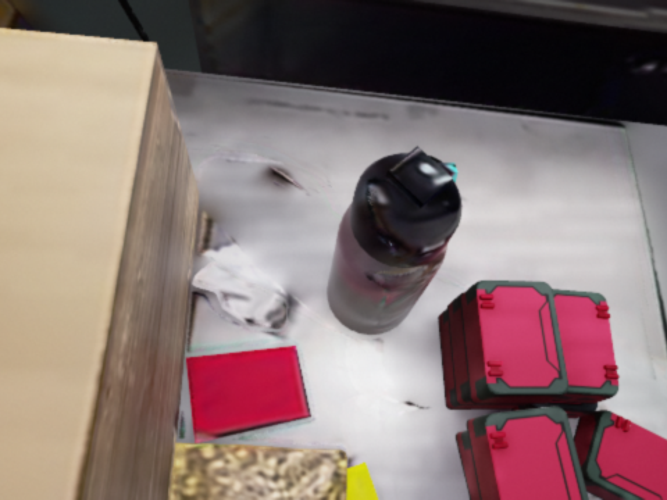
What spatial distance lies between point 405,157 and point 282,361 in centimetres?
26.5

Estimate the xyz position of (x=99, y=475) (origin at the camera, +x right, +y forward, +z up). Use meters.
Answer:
(-0.137, 0.334, -0.132)

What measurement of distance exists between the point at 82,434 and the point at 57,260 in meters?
0.109

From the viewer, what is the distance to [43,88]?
1.332 ft

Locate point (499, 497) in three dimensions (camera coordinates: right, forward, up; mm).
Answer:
(127, 426, -189)

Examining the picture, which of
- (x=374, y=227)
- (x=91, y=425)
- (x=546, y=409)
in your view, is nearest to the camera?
(x=91, y=425)

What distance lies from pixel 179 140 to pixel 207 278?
145 millimetres

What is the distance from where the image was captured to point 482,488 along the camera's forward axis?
1.499ft

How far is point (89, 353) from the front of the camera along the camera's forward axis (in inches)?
13.26

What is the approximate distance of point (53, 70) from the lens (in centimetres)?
41.3

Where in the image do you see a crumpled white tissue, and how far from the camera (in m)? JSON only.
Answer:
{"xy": [242, 297], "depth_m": 0.583}

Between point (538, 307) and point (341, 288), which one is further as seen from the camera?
point (341, 288)

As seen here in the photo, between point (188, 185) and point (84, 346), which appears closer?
point (84, 346)

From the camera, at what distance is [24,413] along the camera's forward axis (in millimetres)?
321

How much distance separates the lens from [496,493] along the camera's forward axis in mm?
429

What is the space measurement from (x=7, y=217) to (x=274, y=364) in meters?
0.290

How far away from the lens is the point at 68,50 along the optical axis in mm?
421

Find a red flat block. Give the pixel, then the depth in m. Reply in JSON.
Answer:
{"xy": [256, 392], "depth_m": 0.562}

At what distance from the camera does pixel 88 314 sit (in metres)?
0.346
